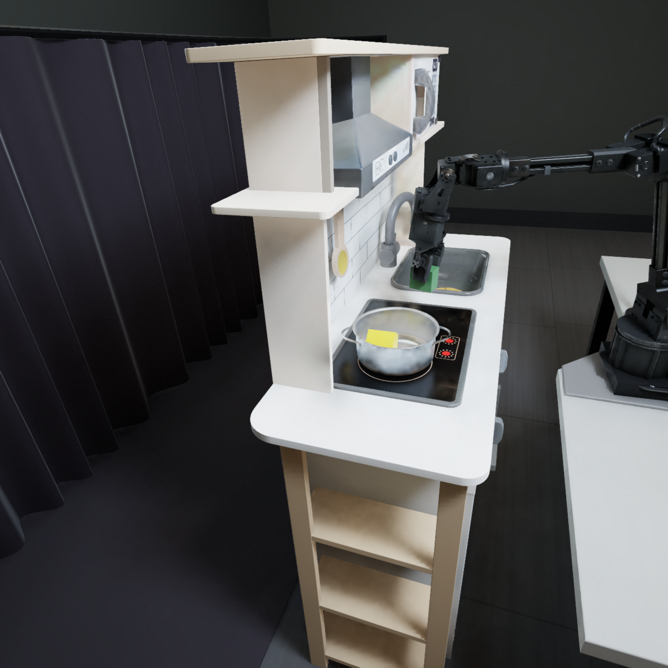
Q: Is the point at (636, 608) farther from the camera than the wooden spoon at (338, 252)? Reply YES or NO.
A: NO.
Q: Is the silver metal pot at (411, 325) located more distant from the camera compared to the point at (231, 222)? Reply YES or NO.
A: NO.
Q: Distance, the wooden spoon at (338, 252) to the silver metal pot at (411, 325)?
A: 0.160 m.
Q: Length of the straight line joining the microwave door at (419, 104) and the tap spout at (392, 221)?
A: 0.223 m.
Q: Is the microwave door at (419, 104) further back in the scene than the tap spout at (392, 221)? Reply YES or NO.
A: NO.
Q: What's the distance to the point at (28, 509) from the camera position?
A: 1.156 m.
